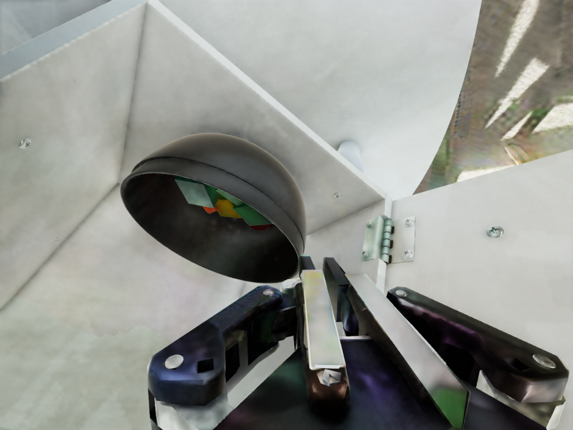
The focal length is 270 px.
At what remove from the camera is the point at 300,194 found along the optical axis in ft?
0.768

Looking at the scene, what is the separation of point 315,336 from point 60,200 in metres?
0.278

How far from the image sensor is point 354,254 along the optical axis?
24.5 cm

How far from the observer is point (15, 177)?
16.5cm

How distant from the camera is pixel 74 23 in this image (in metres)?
0.142

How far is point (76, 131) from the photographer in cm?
19.6

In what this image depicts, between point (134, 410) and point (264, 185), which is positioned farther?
point (134, 410)

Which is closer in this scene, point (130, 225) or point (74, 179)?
point (74, 179)

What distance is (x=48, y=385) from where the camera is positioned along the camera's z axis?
0.908 feet

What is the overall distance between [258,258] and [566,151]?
0.273 metres

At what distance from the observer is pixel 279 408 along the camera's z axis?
6.7 cm

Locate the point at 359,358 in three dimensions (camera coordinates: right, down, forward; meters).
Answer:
(0.023, 0.046, 0.085)

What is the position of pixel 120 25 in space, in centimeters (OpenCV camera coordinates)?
(-10.4, -11.9, 16.7)

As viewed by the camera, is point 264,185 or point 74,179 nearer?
point 264,185

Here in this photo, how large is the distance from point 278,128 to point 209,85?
6.4 cm

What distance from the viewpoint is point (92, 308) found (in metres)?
0.318

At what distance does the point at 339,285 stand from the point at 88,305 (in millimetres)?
329
